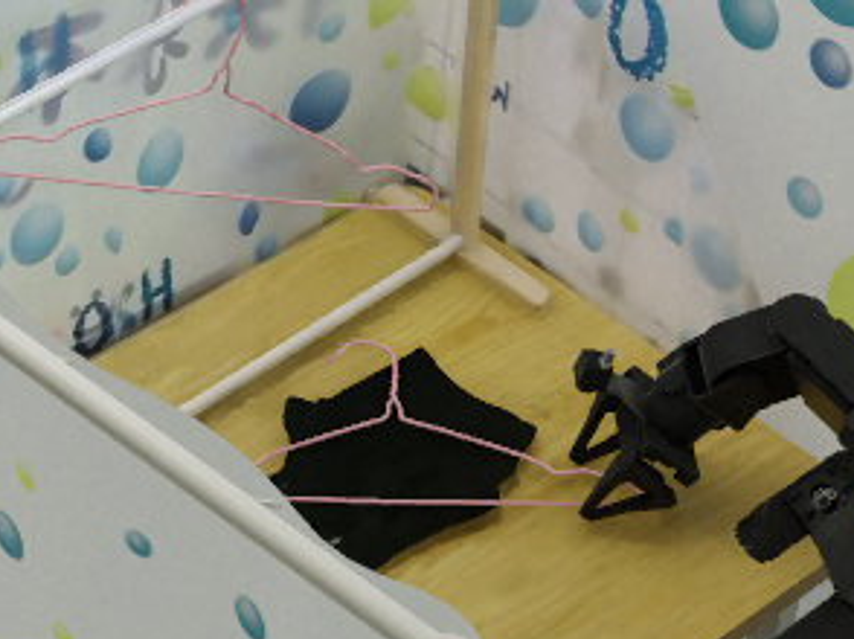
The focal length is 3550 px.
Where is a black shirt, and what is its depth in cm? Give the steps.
Pixel: (312, 469)
Edge pixels: (288, 450), (510, 454)
Size in pixels = √((510 - 288)² + (454 - 450)²) = 222 px
Actual size ≈ 19.3 cm
Distance from the camera = focal length × actual size / size in pixels = 3550 × 19.3 / 222 = 308.6 cm
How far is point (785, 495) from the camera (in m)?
2.238
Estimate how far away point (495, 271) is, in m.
3.229
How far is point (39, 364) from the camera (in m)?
1.911
